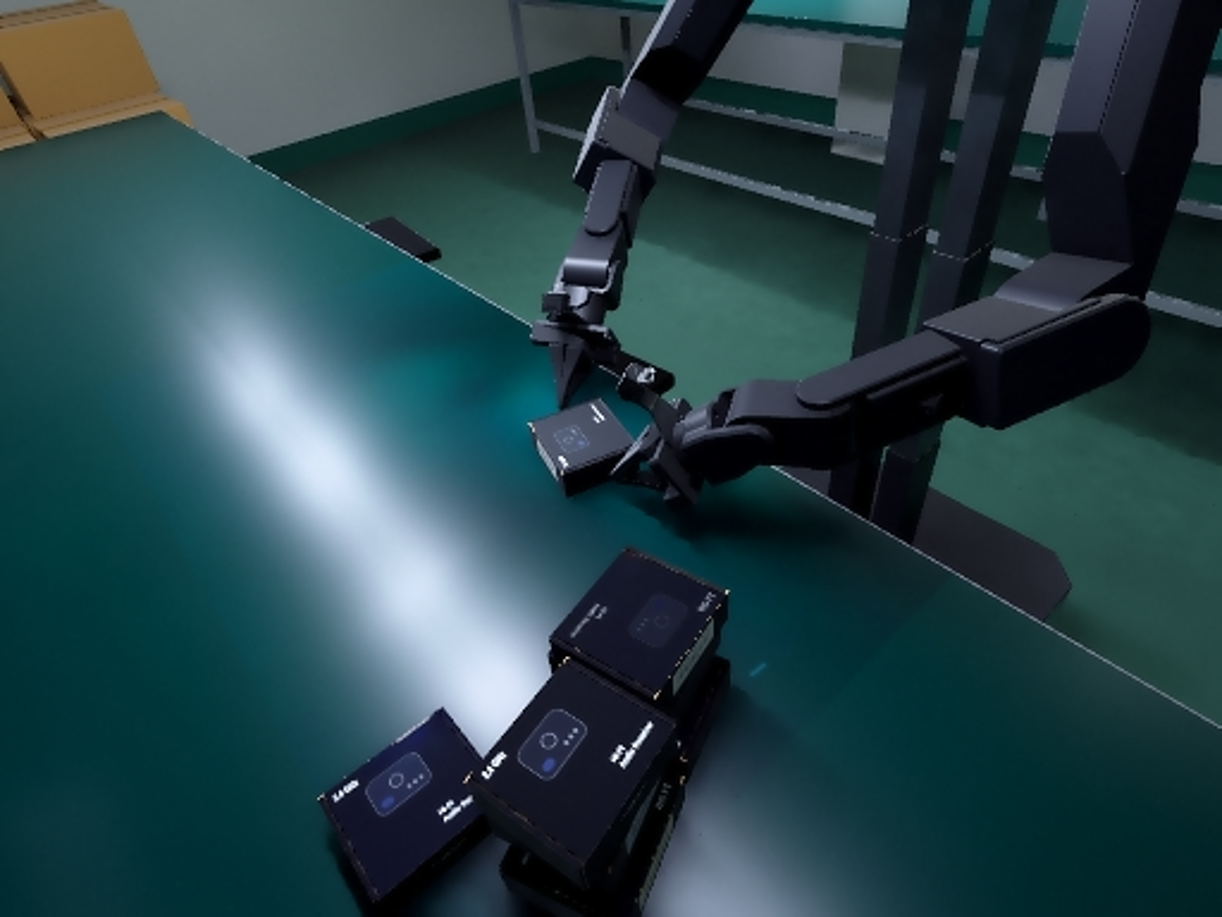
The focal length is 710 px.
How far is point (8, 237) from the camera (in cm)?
155.9
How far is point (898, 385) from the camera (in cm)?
61.0
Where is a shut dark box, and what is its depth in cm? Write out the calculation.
Location: (399, 789)
Edge pixels: (373, 757), (453, 864)
Apparent size = sqrt((453 - 373)**2 + (864 - 757)**2) = 134 px
Actual size ~ 9.8 cm
Distance from the camera = focal length * actual size / apparent size = 710 * 9.8 / 134 = 51.9 cm
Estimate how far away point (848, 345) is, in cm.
245.6
